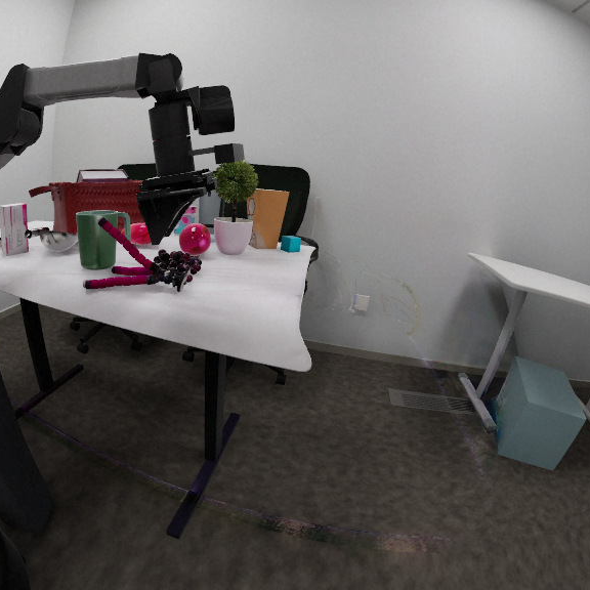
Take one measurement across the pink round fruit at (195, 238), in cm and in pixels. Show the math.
Physical size ≈ 7.5 cm
Opposite edges: (195, 223), (195, 255)
Size in pixels = 255 − 223 = 32 px
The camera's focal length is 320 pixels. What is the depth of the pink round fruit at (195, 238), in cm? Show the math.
Distance = focal length × physical size / size in pixels = 320 × 7.5 / 32 = 75.0 cm
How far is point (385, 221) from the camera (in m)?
1.549
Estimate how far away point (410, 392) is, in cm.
147.0
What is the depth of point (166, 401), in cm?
130.9
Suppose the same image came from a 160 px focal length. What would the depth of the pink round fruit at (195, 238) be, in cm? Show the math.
Distance = focal length × physical size / size in pixels = 160 × 7.5 / 32 = 37.5 cm
